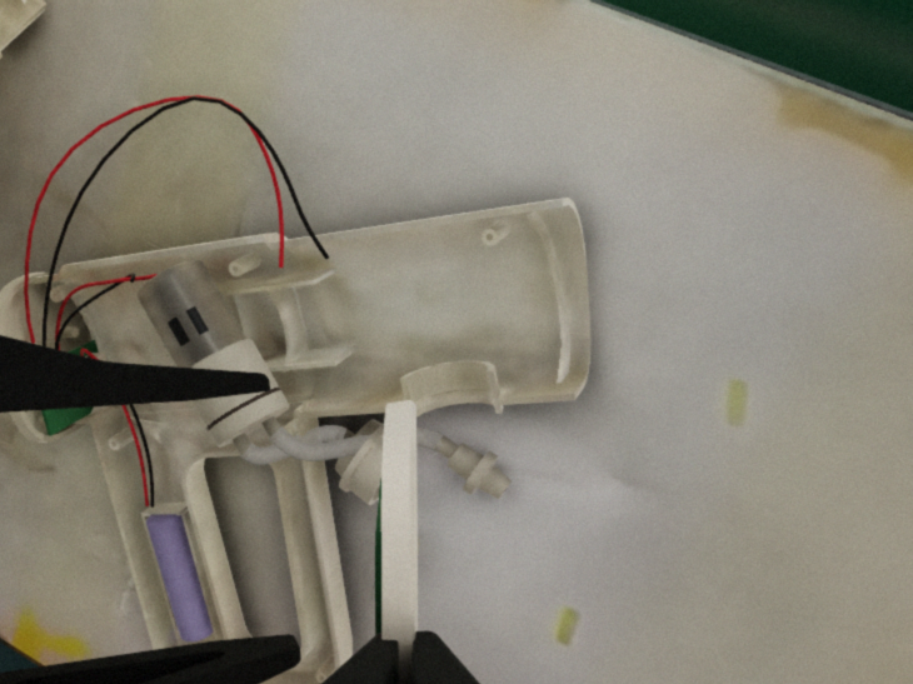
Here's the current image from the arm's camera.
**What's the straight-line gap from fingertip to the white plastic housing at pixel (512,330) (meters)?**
0.198 meters

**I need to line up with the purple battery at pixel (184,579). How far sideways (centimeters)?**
left: 9.1 centimeters

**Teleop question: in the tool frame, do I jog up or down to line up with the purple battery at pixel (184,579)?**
down

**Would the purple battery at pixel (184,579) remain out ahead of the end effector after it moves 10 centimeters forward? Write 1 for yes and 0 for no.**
1

